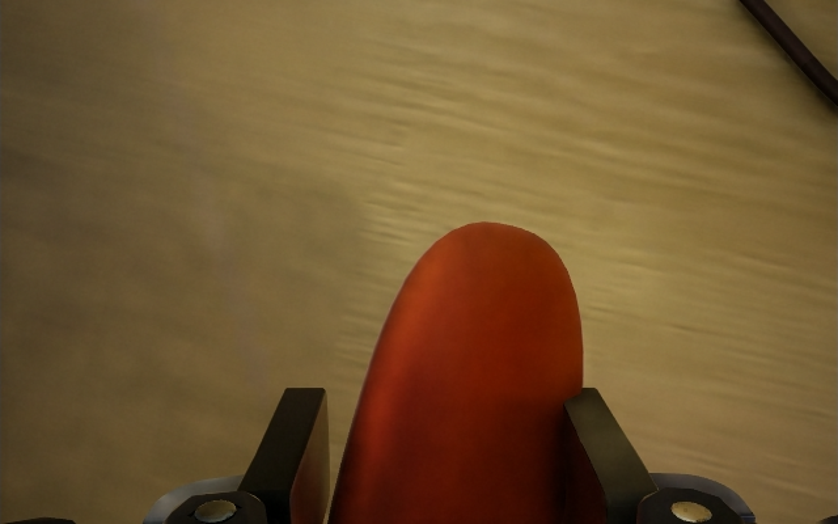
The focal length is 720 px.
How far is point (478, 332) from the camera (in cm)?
12.1
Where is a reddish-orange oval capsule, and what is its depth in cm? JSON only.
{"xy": [458, 338], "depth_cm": 12.1}
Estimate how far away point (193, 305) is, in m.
0.213
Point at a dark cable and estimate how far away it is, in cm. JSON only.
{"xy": [767, 22], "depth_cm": 24.3}
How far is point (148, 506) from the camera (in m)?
0.196
